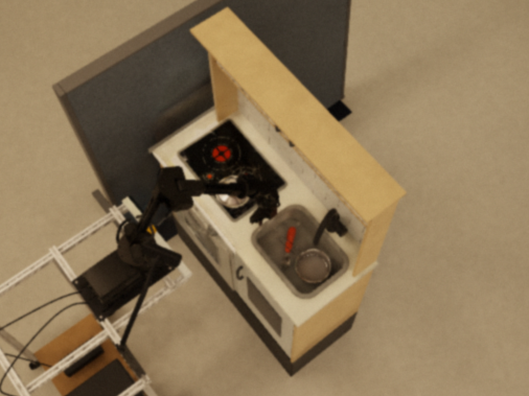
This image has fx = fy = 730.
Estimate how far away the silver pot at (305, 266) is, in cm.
206.8
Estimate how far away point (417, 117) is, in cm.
296.0
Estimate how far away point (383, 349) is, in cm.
254.6
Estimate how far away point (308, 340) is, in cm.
219.3
